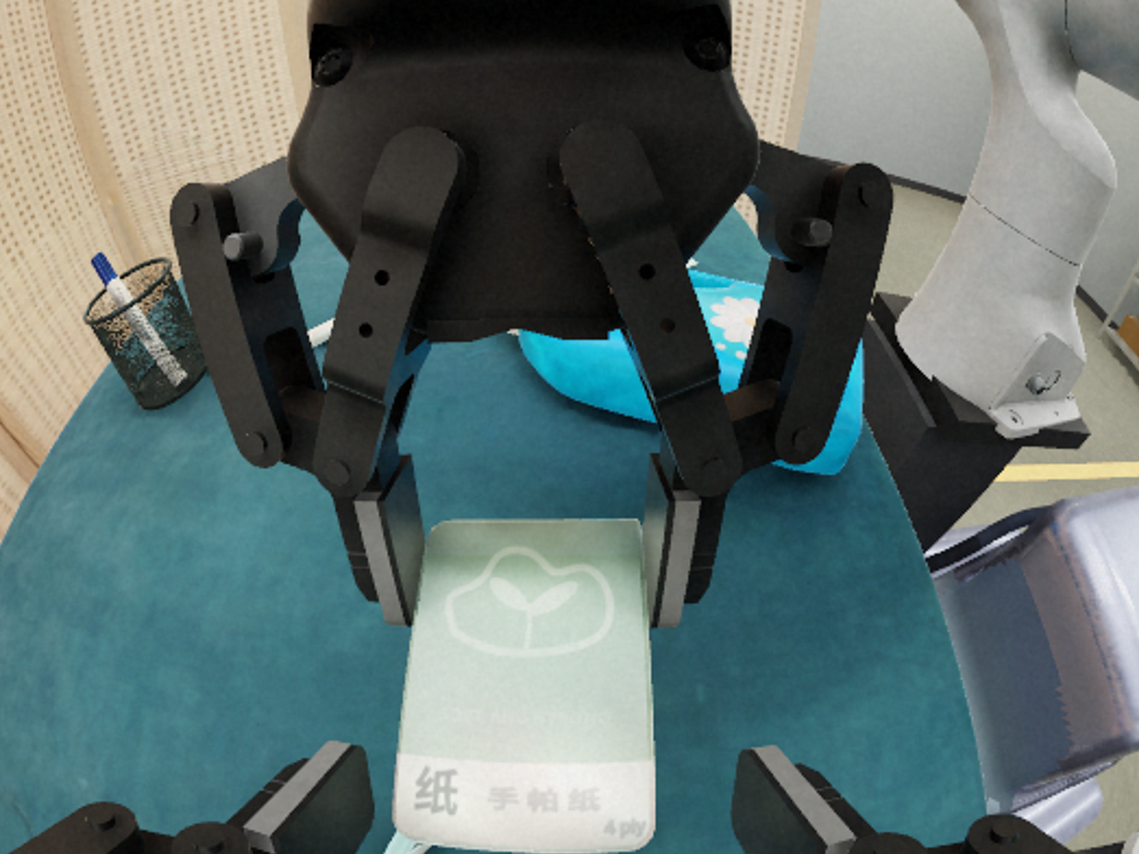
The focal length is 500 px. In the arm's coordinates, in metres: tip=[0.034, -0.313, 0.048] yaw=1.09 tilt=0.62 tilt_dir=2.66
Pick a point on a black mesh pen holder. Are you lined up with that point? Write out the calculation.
Black mesh pen holder: pixel (149, 401)
Going straight down, the gripper lands at: (552, 790)
Offset right in the picture ≈ -0.357 m
Offset up in the picture ≈ 0.241 m
Picture right, in the arm's axes = (cos(yaw), sin(yaw)) = (cos(1.09), sin(1.09)) = (0.462, 0.887)
Picture up, in the arm's axes = (-sin(yaw), cos(yaw)) = (-0.887, 0.462)
Move = offset right * picture right + offset up * picture up = -0.357 * (0.462, 0.887) + 0.241 * (-0.887, 0.462) = (-0.379, -0.205) m
New position = tip + move = (0.034, -0.313) + (-0.379, -0.205) = (-0.345, -0.518) m
Length of the move = sqrt((-0.379)^2 + (-0.205)^2) = 0.431 m
Lined up (within 0.02 m)? 0.431 >= 0.02, so no
